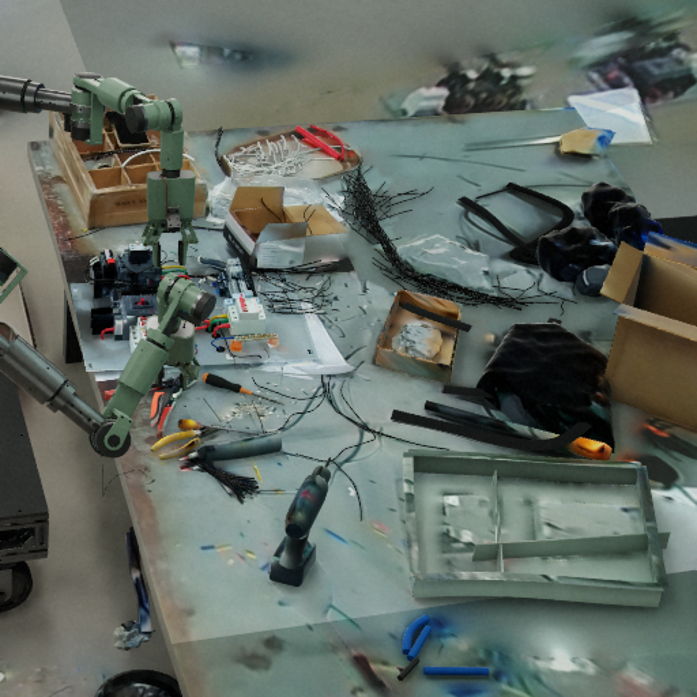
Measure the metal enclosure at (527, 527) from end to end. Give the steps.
True size ≈ 52.9 cm
Endpoints: (405, 522), (669, 533)
Size in pixels = sqrt((669 - 405)^2 + (533 - 522)^2) = 264 px
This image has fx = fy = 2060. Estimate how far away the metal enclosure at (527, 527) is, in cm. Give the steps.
Depth = focal length * true size / size in pixels = 2060 * 52.9 / 264 = 412.8 cm
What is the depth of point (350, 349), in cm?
454.6
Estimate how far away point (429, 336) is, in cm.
456.1
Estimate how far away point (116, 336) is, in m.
4.456
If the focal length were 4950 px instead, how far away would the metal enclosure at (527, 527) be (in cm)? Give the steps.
Depth = focal length * true size / size in pixels = 4950 * 52.9 / 264 = 991.9 cm
